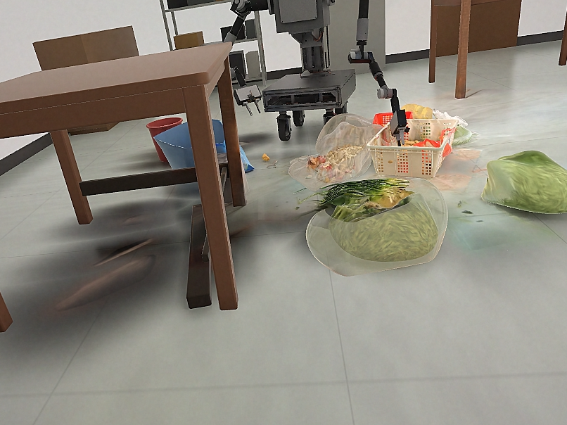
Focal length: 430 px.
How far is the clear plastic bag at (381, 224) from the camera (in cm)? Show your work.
True span ≈ 50.7 cm
Endpoints: (306, 239), (448, 212)
Apparent span = √((448 − 306)² + (239 − 212)²) = 145 px
Distance from the camera = focal length × true span ÷ apparent span = 430 × 50.7 ÷ 145 = 150.4 cm
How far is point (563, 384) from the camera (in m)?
0.980
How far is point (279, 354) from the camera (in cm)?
118.8
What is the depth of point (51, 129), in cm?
116.9
